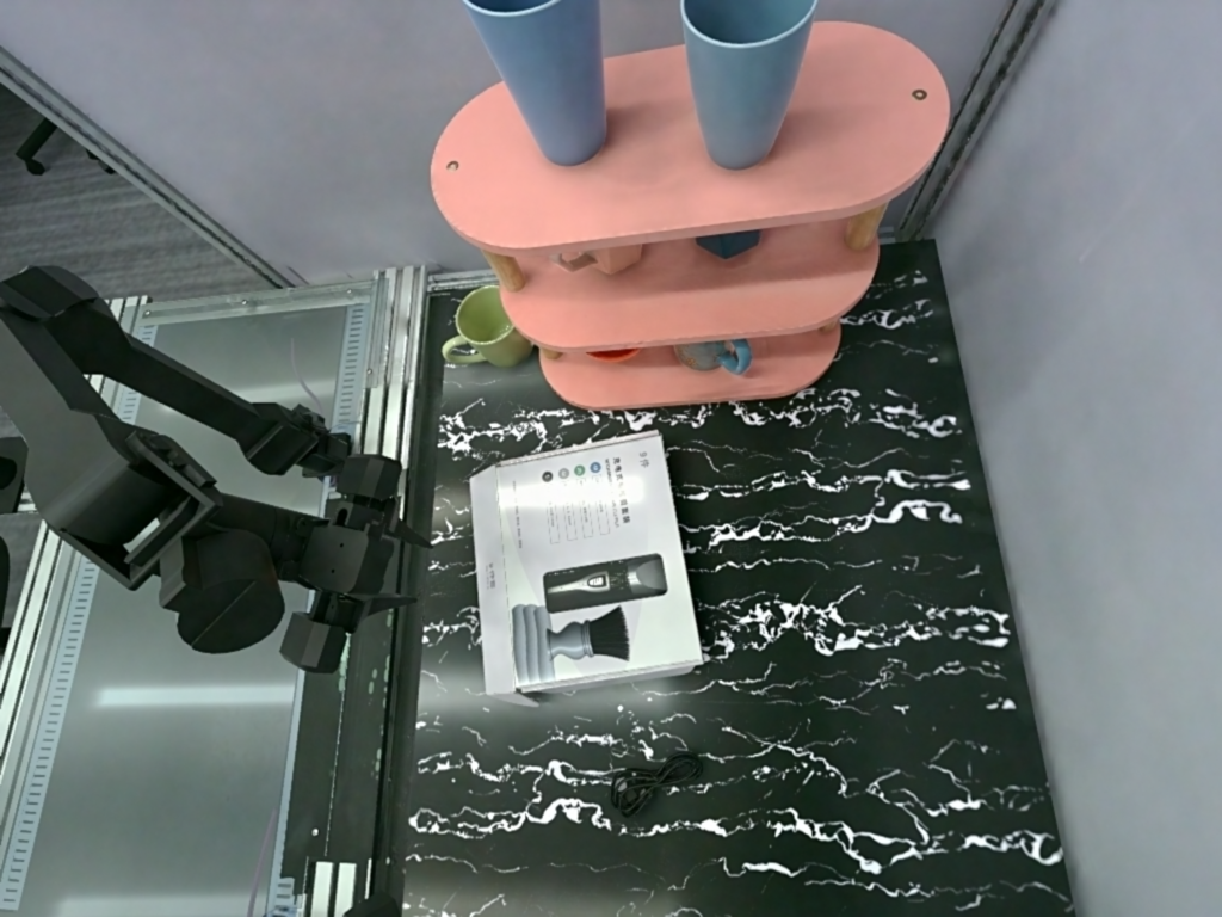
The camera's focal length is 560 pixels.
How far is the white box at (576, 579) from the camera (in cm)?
65.6
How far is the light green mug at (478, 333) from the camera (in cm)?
75.7
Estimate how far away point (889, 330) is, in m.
0.745
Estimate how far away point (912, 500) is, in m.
0.680
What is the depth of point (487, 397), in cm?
81.4
